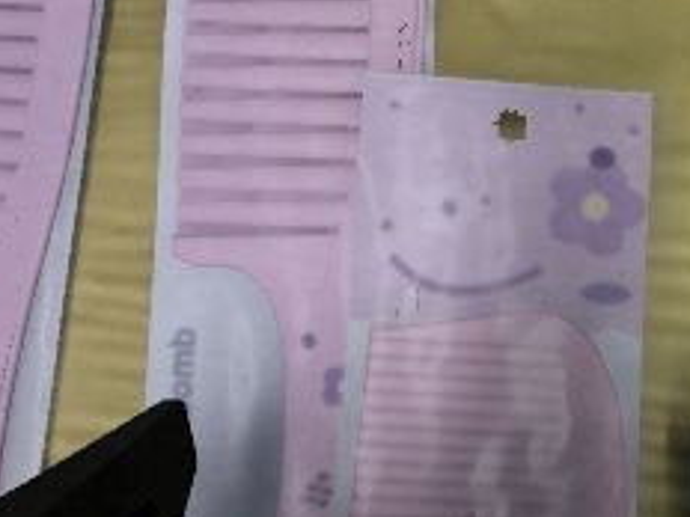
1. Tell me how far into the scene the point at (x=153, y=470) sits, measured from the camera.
103 mm.
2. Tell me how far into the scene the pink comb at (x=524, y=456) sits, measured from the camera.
132 mm.
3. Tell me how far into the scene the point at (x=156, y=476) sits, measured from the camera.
105 mm.
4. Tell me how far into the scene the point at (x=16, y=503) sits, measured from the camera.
82 mm.
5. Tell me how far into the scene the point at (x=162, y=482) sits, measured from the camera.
107 mm.
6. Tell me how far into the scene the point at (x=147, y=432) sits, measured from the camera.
101 mm.
